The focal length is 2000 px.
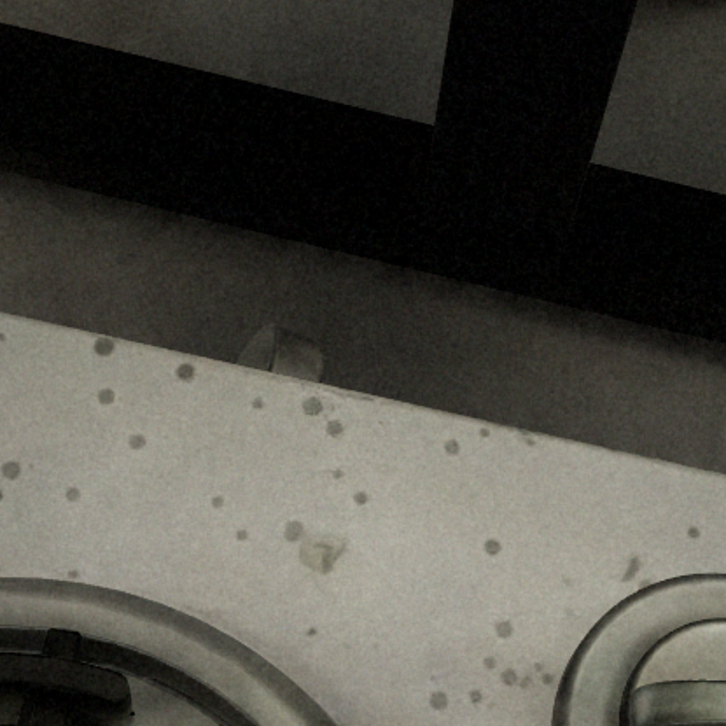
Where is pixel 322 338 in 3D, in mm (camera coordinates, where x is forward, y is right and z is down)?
(978, -20, -12)

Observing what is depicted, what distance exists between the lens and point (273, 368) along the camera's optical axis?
0.38 m

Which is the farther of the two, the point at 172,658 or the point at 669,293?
the point at 669,293

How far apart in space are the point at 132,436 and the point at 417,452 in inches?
1.91

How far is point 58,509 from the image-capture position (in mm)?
333

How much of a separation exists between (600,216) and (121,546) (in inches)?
26.35

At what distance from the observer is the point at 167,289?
0.98 meters

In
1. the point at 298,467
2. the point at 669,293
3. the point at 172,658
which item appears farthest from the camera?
the point at 669,293

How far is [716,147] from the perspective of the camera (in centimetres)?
103.6

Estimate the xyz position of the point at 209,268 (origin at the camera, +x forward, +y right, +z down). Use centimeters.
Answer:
(99.1, -7.6, -4.7)

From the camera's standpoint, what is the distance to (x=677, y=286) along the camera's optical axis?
3.147 ft

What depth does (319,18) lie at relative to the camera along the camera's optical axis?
105.7 cm

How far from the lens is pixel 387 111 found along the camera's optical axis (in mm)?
1035

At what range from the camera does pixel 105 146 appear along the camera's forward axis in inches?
38.44

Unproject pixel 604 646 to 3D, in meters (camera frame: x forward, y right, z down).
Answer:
(0.321, 0.039, 0.046)

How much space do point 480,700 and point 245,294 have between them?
0.67 metres

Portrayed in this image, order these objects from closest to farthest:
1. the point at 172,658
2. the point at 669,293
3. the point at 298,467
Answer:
the point at 172,658, the point at 298,467, the point at 669,293

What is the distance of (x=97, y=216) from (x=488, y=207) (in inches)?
7.99

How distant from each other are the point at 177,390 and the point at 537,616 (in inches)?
2.85

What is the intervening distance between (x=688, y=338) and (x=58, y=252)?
0.32 metres

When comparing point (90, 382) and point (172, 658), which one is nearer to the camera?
point (172, 658)

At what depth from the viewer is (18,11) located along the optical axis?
105.0cm

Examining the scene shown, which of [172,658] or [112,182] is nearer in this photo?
[172,658]
